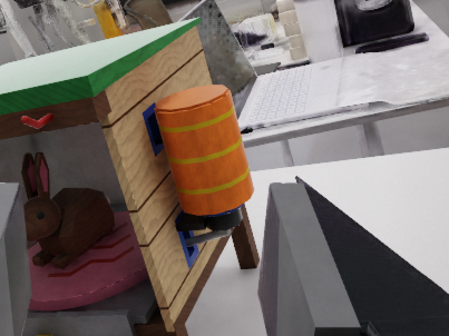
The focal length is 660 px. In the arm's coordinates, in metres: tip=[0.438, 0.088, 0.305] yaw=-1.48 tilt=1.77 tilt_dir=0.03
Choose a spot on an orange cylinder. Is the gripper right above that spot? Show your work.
Orange cylinder: at (197, 110)
Where the gripper would land: below the image
Gap right in the image ≈ 0.020 m
Gap up in the image ≈ 0.248 m
Image right, in the arm's axes = (cos(yaw), sin(yaw)) = (cos(-1.48), sin(-1.48)) = (0.091, -0.996)
Image up, in the arm's axes = (-sin(yaw), cos(yaw)) = (0.996, 0.091)
Move = gap right · image right + gap up · image up = 0.020 · (0.091, -0.996) + 0.248 · (0.996, 0.091) = (0.249, 0.003) m
New position = tip + move = (0.438, 0.088) + (0.249, 0.003) = (0.687, 0.091) m
Distance to move = √(0.249² + 0.003²) = 0.249 m
Lined up (within 0.02 m)? 0.249 ≥ 0.02, so no
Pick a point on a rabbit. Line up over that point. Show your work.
Rabbit: at (62, 230)
Where the gripper would land: below the image
Gap right in the image ≈ -0.097 m
Gap up in the image ≈ 0.325 m
Image right, in the arm's axes = (cos(yaw), sin(yaw)) = (cos(-1.48), sin(-1.48)) = (0.091, -0.996)
Image up, in the arm's axes = (-sin(yaw), cos(yaw)) = (0.996, 0.091)
Move = gap right · image right + gap up · image up = -0.097 · (0.091, -0.996) + 0.325 · (0.996, 0.091) = (0.315, 0.126) m
New position = tip + move = (0.438, 0.088) + (0.315, 0.126) = (0.753, 0.214) m
Distance to move = √(0.315² + 0.126²) = 0.339 m
Already lined up (within 0.02 m)? 0.339 ≥ 0.02, so no
